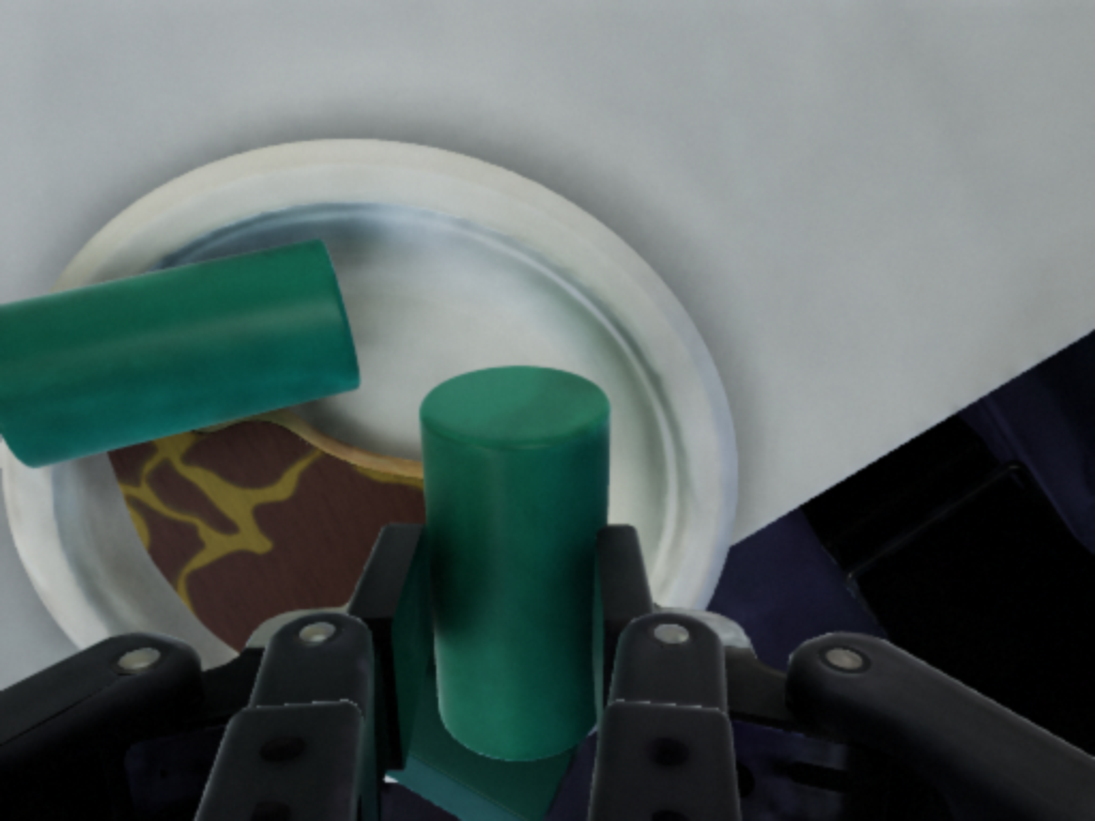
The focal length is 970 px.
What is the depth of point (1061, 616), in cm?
29.4
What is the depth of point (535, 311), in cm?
19.8
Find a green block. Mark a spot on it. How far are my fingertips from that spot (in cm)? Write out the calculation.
Where the fingertips would meet: pixel (510, 573), depth ≈ 15.7 cm
Green block: pixel (492, 563), depth ≈ 14.3 cm
Ahead = object depth - fingertip depth = 14.3 - 15.7 = -1.4 cm
Right of the fingertips ≈ -0.2 cm
Down from the fingertips ≈ -0.4 cm
Straight-line distance = √(ahead² + right² + down²) = √((-1.4)² + (-0.2)² + (-0.4)²) = 1.5 cm
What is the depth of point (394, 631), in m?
0.122
